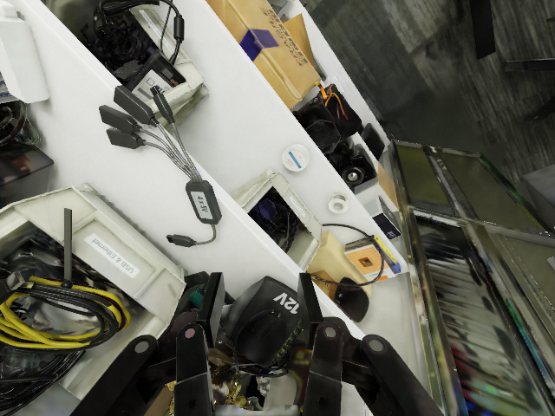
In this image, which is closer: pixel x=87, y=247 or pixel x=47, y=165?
Closer: pixel x=87, y=247
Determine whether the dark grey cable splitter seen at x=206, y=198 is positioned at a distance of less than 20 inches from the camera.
yes
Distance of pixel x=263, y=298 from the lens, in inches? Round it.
11 inches or so.
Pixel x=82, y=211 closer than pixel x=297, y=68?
yes
